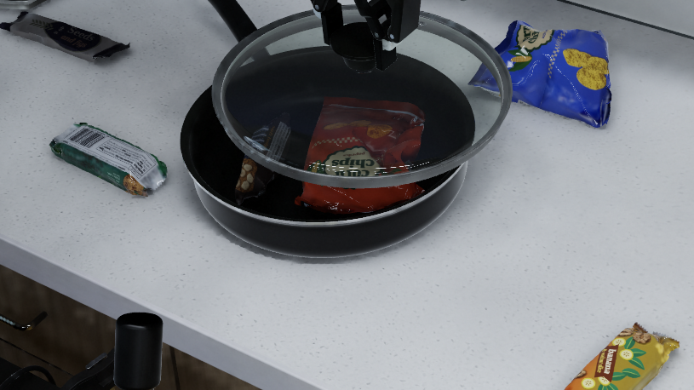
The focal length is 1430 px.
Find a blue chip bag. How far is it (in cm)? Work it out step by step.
Pixel: (559, 73)
Edges: (548, 111), (558, 29)
Size in pixels = √((558 - 548)² + (111 - 29)²) = 83 px
Actual size ≈ 8.6 cm
Distance = focal length × actual size / size in pixels = 1430 × 8.6 / 83 = 148.2 cm
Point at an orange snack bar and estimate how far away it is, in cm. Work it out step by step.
Pixel: (625, 364)
Edges: (604, 348), (643, 387)
Size in pixels = √((643 - 604)² + (387 - 348)²) = 55 px
Actual size ≈ 4.3 cm
Distance = focal length × actual size / size in pixels = 1430 × 4.3 / 55 = 111.8 cm
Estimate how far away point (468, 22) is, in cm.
160.9
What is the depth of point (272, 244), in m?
1.273
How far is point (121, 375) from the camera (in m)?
0.729
